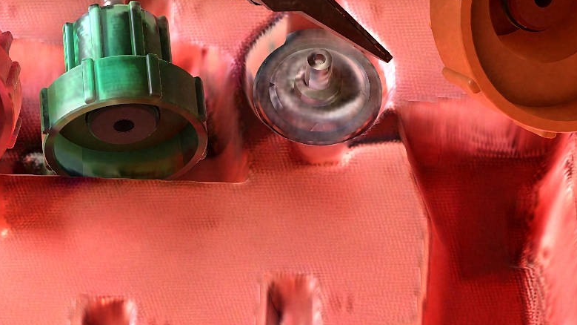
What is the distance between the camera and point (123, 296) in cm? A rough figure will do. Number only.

80

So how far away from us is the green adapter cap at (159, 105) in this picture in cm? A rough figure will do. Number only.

79

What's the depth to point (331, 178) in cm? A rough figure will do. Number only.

82

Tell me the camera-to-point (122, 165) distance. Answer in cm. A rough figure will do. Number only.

83

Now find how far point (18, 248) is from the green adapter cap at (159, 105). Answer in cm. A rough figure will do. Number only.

6

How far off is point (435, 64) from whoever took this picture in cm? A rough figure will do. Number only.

84

